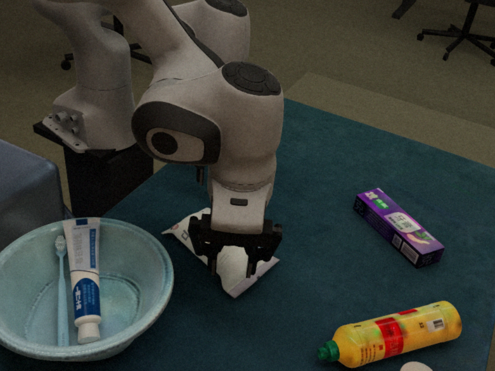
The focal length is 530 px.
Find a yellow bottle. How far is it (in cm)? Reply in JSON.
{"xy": [364, 335], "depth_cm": 76.7}
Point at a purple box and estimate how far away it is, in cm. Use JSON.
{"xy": [416, 247], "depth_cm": 96.4}
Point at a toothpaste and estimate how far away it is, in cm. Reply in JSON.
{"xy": [88, 310], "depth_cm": 76.2}
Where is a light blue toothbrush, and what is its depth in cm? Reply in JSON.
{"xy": [61, 299], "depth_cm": 78.7}
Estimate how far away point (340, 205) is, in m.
1.10
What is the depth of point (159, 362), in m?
0.76
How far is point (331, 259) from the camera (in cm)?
97.1
